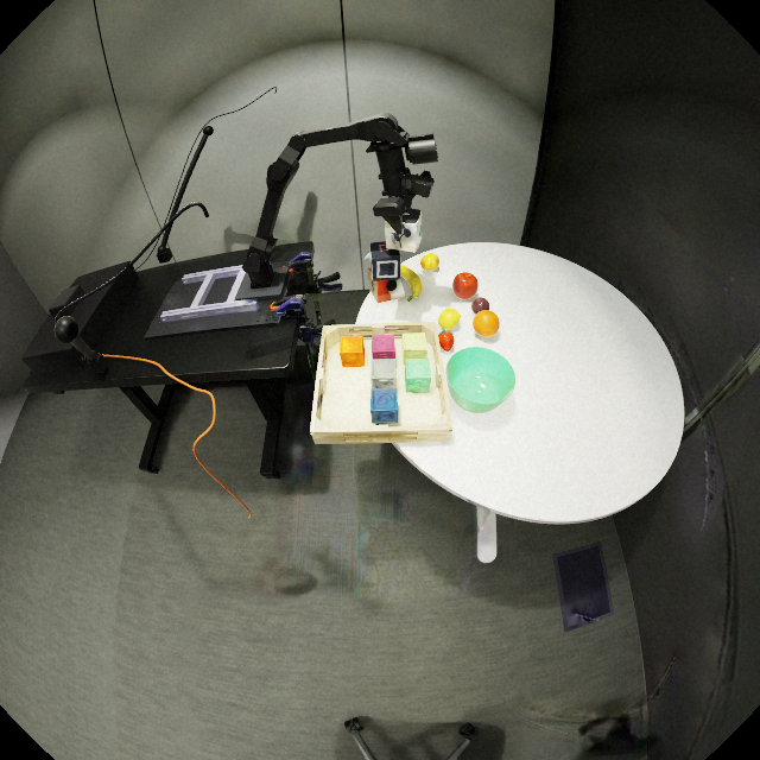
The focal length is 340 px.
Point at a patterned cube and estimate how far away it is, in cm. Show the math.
Location: (386, 266)
Edge pixels: (369, 262), (400, 259)
Span in pixels = √((400 − 369)² + (262 − 259)²) = 31 px
True span ≈ 7.9 cm
Depth = focal length × true span / span in pixels = 340 × 7.9 / 31 = 86.6 cm
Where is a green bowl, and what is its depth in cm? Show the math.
Location: (489, 385)
Edge pixels: (446, 380), (515, 380)
Span in pixels = 515 − 446 = 69 px
True span ≈ 15.1 cm
Depth = focal length × true span / span in pixels = 340 × 15.1 / 69 = 74.4 cm
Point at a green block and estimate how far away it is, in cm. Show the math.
Location: (423, 379)
Edge pixels: (418, 358), (418, 391)
Span in pixels = 391 − 358 = 33 px
True span ≈ 7.3 cm
Depth = focal length × true span / span in pixels = 340 × 7.3 / 33 = 75.2 cm
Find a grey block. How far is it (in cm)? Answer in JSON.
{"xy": [379, 368], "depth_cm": 75.0}
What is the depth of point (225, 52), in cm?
94.3
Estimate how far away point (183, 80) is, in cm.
100.2
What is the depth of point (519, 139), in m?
1.379
